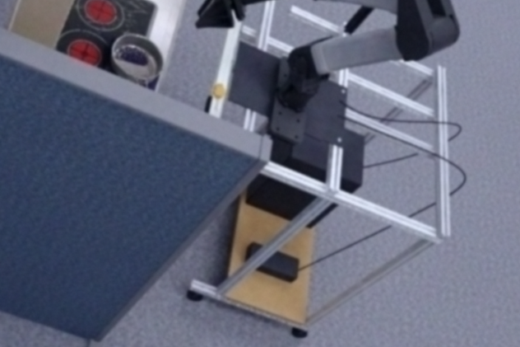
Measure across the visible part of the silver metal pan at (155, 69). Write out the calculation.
Physical size ≈ 9.8 cm
Opposite edges: (112, 48), (162, 69)
Size in the image = √((162 − 112)² + (69 − 48)²) = 54 px
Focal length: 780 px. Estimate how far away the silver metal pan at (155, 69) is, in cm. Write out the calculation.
Distance from the camera = focal length × physical size / size in the image = 780 × 9.8 / 54 = 141.6 cm
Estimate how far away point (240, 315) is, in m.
2.013
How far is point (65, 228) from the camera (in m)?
1.416
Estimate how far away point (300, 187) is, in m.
1.512
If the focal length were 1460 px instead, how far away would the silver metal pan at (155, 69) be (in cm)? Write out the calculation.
Distance from the camera = focal length × physical size / size in the image = 1460 × 9.8 / 54 = 265.0 cm
